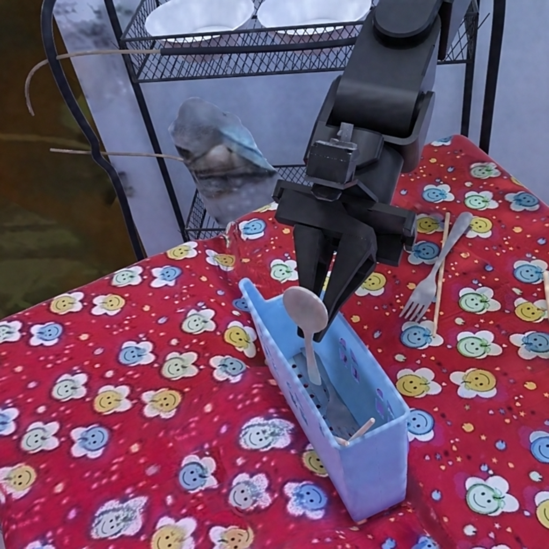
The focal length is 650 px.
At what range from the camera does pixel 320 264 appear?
1.628ft

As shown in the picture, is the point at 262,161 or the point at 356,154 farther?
the point at 262,161

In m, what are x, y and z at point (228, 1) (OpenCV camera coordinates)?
(-0.068, -0.407, 0.971)

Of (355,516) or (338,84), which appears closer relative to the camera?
(338,84)

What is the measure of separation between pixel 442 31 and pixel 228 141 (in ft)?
1.922

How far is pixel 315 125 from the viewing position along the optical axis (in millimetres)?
473

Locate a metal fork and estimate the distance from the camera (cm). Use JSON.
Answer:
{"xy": [429, 291], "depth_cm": 70.0}

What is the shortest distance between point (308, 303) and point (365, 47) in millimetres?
199

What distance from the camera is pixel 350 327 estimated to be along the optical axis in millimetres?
548

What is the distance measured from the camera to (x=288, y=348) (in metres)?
0.680

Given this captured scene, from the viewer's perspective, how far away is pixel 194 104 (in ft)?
3.518

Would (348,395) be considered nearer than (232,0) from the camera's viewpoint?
Yes

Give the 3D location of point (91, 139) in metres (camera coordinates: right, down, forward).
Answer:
(-0.267, -0.197, 0.950)

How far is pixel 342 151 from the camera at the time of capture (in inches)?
14.95

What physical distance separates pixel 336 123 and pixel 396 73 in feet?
0.179

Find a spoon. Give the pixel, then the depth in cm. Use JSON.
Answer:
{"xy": [307, 302], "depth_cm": 43.3}

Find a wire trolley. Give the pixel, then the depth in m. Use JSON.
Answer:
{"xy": [345, 42], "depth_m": 0.791}

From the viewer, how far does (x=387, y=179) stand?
0.464 metres

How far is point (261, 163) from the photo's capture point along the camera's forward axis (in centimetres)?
110.4

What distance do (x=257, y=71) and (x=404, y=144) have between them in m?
0.483
